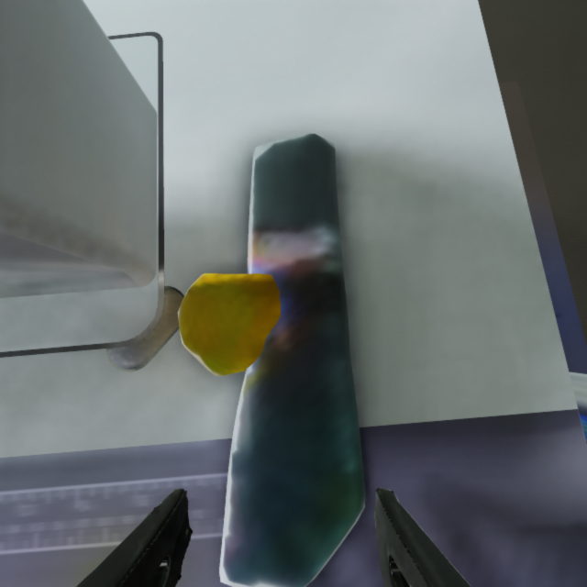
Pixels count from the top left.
Does point (194, 304) sit beyond the 6 inches mark from the camera? Return JSON.

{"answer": false}

I'd like the distance from the camera to point (526, 385). [inches] Return JSON.

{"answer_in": 4.4}

Tell me: the dark teal cloth seen at (270, 536) or point (417, 149), which is nearer the camera? Return JSON.

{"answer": "dark teal cloth seen at (270, 536)"}

Which is farther from the spot the photo was taken from, point (532, 46) or point (530, 283)? Return JSON.

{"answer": "point (532, 46)"}

Estimate the camera's range to point (324, 50). [inches] Return JSON.

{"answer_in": 5.6}

